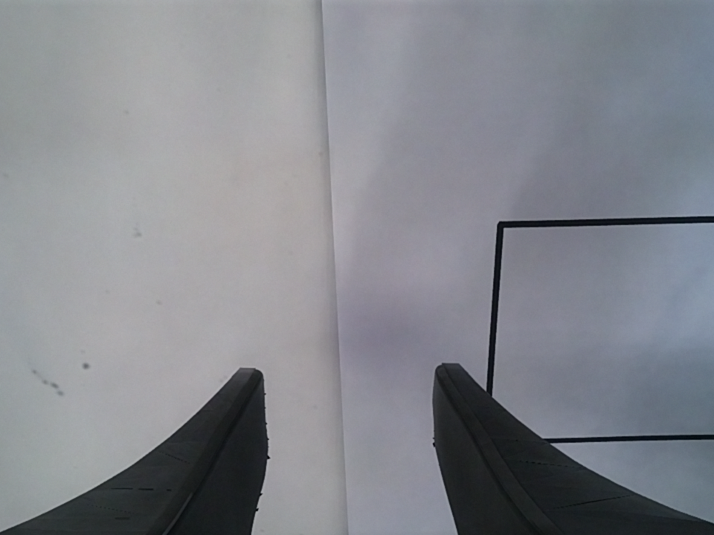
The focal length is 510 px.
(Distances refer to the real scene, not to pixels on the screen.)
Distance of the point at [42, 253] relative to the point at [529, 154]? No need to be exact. 15 cm
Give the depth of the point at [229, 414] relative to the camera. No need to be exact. 10 cm
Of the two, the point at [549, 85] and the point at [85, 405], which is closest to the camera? the point at [549, 85]
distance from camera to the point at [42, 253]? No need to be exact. 16 cm
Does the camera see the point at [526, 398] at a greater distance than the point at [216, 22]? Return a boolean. true
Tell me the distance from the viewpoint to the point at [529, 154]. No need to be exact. 15 cm
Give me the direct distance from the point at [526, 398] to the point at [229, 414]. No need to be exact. 12 cm
